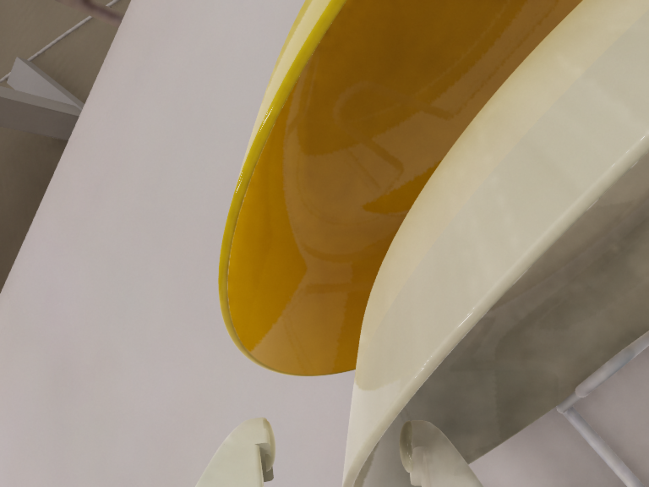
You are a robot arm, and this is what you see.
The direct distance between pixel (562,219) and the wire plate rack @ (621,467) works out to 18cm.
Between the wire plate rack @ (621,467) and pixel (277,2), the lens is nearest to the wire plate rack @ (621,467).
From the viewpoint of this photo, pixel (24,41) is 166cm away.
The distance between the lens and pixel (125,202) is 41cm.
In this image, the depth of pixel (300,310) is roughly 19cm.
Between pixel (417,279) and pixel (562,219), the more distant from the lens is pixel (417,279).
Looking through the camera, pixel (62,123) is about 141cm away.
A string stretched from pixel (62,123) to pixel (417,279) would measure 145cm.
